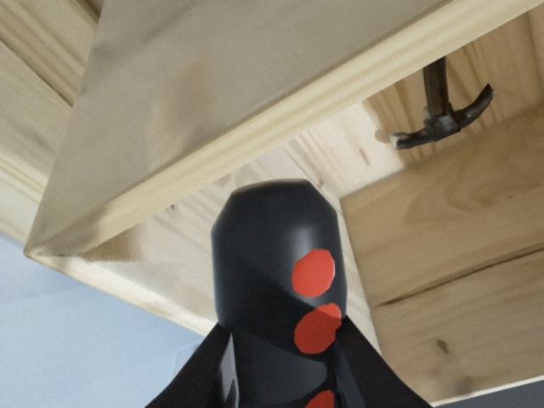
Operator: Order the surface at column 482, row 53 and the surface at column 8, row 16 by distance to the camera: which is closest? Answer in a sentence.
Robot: The nearer one is the surface at column 8, row 16.
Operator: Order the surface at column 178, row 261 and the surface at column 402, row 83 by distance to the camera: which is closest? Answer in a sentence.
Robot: The nearer one is the surface at column 178, row 261.
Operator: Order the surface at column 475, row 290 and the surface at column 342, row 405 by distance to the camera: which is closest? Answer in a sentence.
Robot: The nearer one is the surface at column 342, row 405.
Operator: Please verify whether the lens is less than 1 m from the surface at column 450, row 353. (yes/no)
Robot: yes
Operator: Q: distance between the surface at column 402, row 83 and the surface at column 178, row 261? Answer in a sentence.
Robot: I get 0.389 m.
